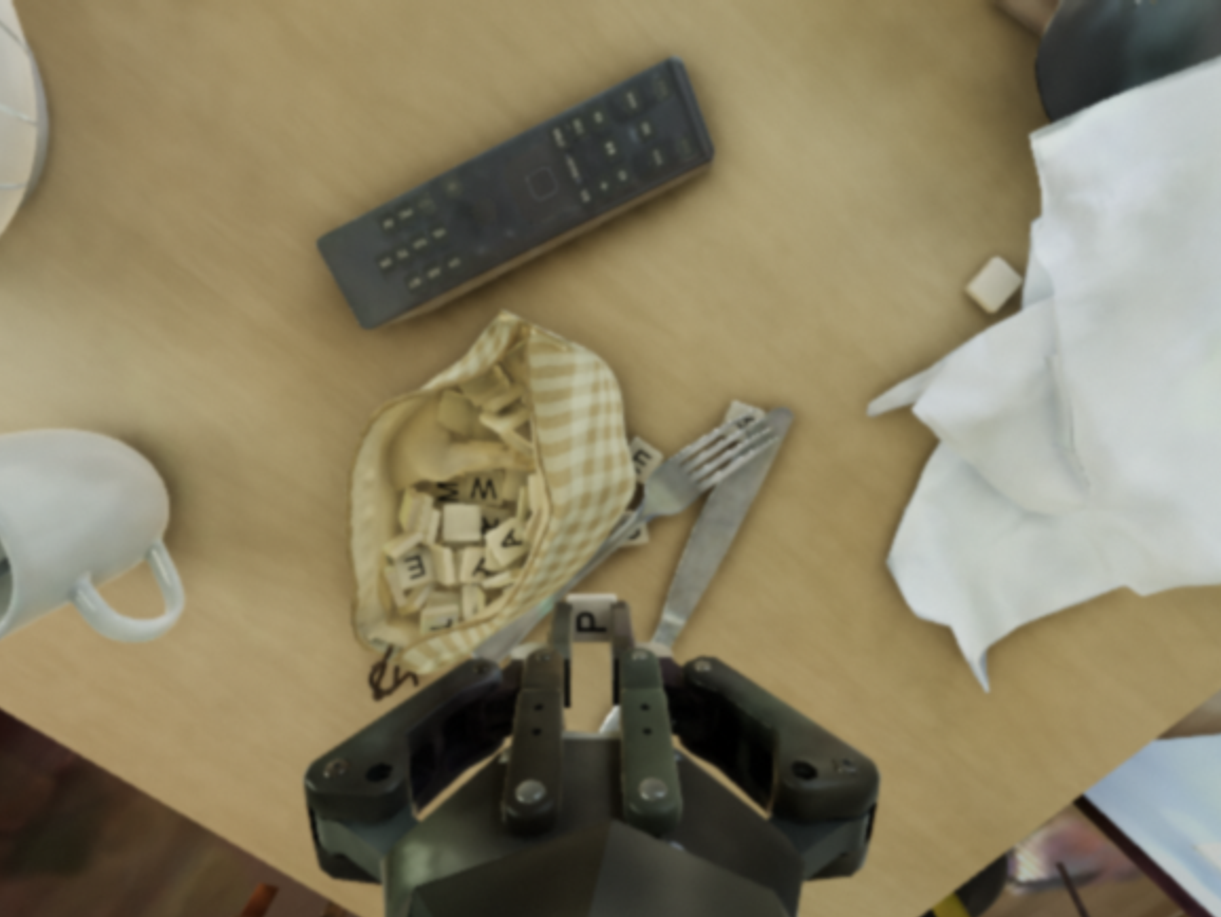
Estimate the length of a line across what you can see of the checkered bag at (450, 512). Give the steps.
True span: about 15.9 cm
Edge pixels: (353, 589), (616, 383)
Span in the image = sqrt((616 - 353)^2 + (589 - 383)^2) = 334 px
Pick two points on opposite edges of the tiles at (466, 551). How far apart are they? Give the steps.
True span: about 5.1 cm
Edge pixels: (422, 543), (521, 561)
Span in the image = sqrt((521 - 422)^2 + (561 - 543)^2) = 101 px
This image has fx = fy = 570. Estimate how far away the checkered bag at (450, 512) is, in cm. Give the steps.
Depth = focal length * true span / span in the image = 570 * 15.9 / 334 = 27.1 cm
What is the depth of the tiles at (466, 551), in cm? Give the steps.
Depth = focal length * true span / span in the image = 570 * 5.1 / 101 = 28.8 cm
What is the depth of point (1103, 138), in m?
0.201
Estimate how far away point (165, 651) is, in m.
0.340
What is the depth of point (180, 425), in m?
0.302
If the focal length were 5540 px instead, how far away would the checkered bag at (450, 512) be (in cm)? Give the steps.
Depth = focal length * true span / span in the image = 5540 * 15.9 / 334 = 263.7 cm
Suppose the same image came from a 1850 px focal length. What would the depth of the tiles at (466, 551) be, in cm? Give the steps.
Depth = focal length * true span / span in the image = 1850 * 5.1 / 101 = 93.4 cm
